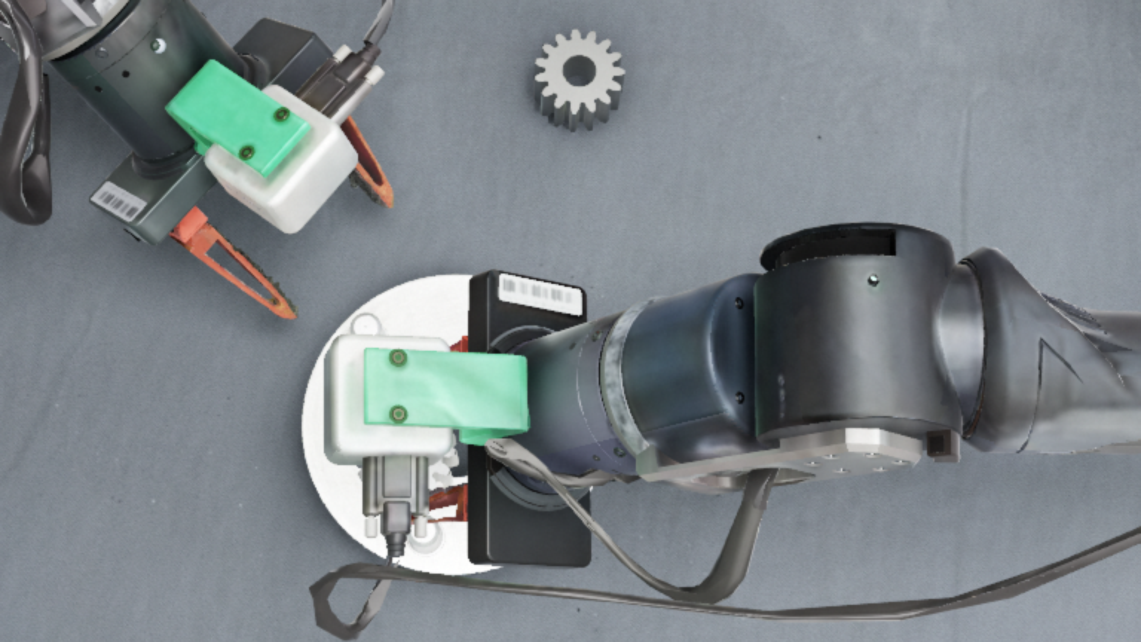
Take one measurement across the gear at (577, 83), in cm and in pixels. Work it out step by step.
Physical span ~ 4.2 cm
Edge pixels: (570, 130), (584, 40)
Apparent span = sqrt((584 - 570)**2 + (130 - 40)**2) = 91 px
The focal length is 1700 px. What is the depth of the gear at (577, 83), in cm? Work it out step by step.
Depth = focal length * physical span / apparent span = 1700 * 4.2 / 91 = 78.5 cm
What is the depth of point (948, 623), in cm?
75.9
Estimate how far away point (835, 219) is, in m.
0.803
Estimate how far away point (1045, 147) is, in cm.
81.5
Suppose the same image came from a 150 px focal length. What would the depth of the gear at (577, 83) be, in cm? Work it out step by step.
Depth = focal length * physical span / apparent span = 150 * 4.2 / 91 = 6.9 cm
